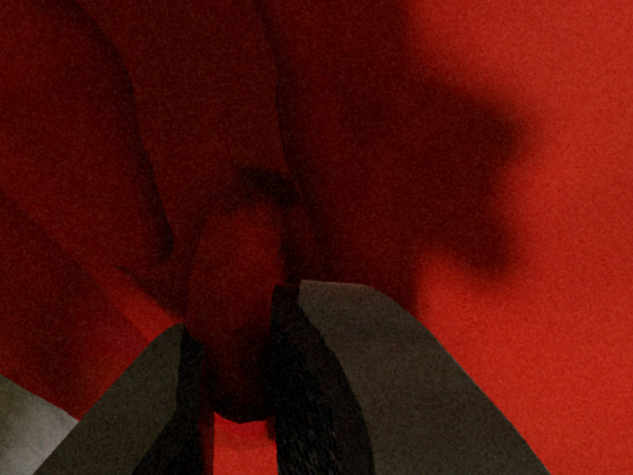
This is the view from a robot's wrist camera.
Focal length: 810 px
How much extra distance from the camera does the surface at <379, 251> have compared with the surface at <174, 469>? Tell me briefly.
About 3.0cm further away.

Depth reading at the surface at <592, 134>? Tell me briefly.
Looks like 9.9cm.

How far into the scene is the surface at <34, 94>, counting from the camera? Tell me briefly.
I'd say 11.0cm.

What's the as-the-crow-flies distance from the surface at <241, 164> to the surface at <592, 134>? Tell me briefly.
Estimated: 4.3cm.

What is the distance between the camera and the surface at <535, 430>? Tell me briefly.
That's 12.4cm.

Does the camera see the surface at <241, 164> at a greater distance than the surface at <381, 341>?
Yes

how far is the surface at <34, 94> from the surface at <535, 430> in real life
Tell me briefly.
It comes to 8.9cm.

